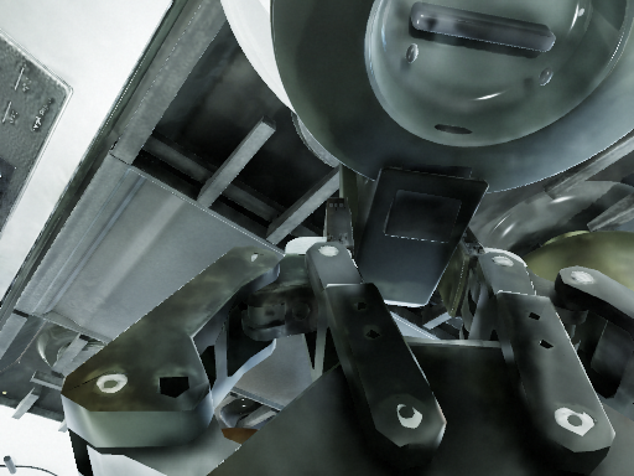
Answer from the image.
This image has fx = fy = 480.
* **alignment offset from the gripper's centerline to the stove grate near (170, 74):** 10.6 centimetres left, then 3.2 centimetres up
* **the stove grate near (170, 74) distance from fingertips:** 17.3 centimetres
